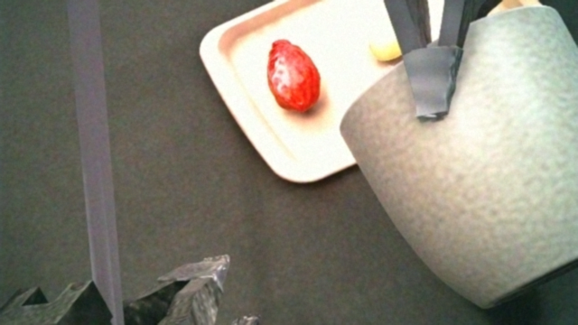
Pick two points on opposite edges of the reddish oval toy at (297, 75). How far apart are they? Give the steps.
Real span ≈ 3.4 cm
Opposite edges: (267, 75), (319, 75)
Span in the image = 319 - 267 = 52 px
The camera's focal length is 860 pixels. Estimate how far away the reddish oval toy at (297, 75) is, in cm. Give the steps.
Depth = focal length · real span / span in the image = 860 · 3.4 / 52 = 56.2 cm
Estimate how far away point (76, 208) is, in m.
0.537
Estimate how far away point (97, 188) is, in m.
0.353
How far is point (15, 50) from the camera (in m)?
0.623
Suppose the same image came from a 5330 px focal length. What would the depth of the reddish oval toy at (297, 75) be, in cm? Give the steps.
Depth = focal length · real span / span in the image = 5330 · 3.4 / 52 = 348.5 cm
